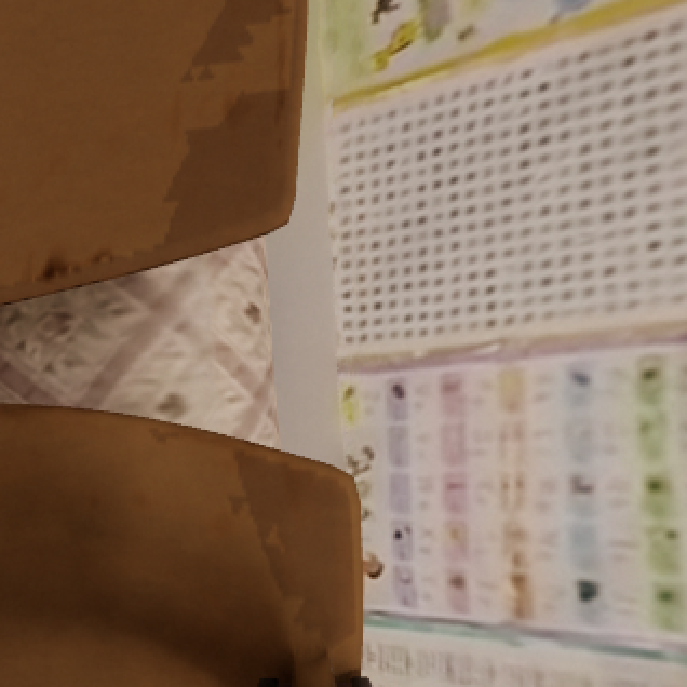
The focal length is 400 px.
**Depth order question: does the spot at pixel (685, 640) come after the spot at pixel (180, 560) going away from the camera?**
Yep

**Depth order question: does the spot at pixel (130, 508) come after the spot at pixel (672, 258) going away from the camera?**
Nope

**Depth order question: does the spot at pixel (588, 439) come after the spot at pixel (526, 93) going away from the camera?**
Nope

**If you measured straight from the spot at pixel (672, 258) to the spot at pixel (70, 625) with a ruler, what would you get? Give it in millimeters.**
Roughly 645 mm

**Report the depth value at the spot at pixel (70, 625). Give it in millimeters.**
Roughly 97 mm

